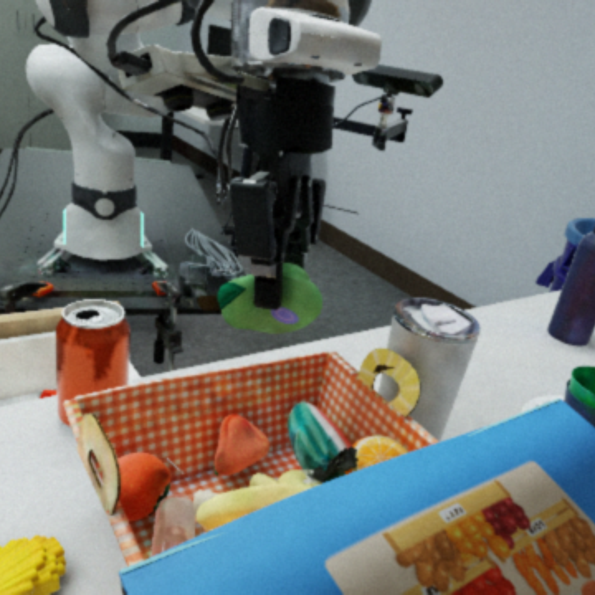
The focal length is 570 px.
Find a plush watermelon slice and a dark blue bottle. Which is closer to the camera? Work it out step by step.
Plush watermelon slice: pixel (316, 450), depth ≈ 52.9 cm
Dark blue bottle: pixel (575, 319), depth ≈ 96.1 cm
Depths: 52.9 < 96.1
Answer: plush watermelon slice
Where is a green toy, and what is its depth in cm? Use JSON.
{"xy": [237, 298], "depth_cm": 46.5}
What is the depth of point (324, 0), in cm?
39.7
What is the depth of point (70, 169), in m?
1.823
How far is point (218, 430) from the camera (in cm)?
54.1
